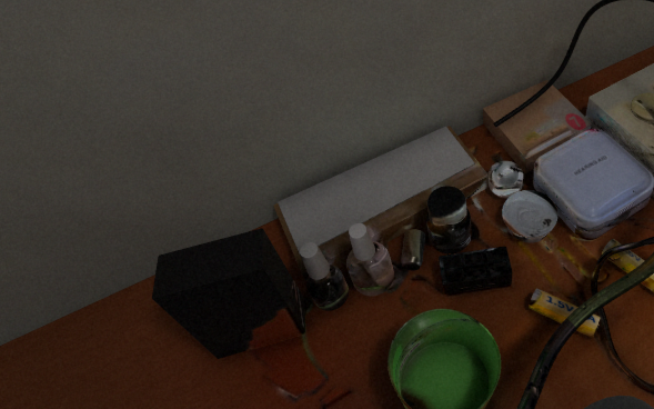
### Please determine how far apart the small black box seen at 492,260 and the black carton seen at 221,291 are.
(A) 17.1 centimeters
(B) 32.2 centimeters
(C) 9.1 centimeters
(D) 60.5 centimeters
A

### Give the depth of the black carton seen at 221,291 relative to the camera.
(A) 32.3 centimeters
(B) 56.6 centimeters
A

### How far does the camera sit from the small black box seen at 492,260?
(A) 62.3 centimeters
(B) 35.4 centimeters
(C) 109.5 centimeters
B

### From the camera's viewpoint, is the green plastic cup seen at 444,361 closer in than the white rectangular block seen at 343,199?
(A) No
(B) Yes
B

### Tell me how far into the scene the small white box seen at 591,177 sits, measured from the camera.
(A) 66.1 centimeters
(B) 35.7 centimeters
B

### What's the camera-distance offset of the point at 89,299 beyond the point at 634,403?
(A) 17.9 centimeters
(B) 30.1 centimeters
B

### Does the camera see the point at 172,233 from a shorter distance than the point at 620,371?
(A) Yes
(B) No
B

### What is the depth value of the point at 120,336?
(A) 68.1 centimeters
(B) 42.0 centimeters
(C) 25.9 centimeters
B

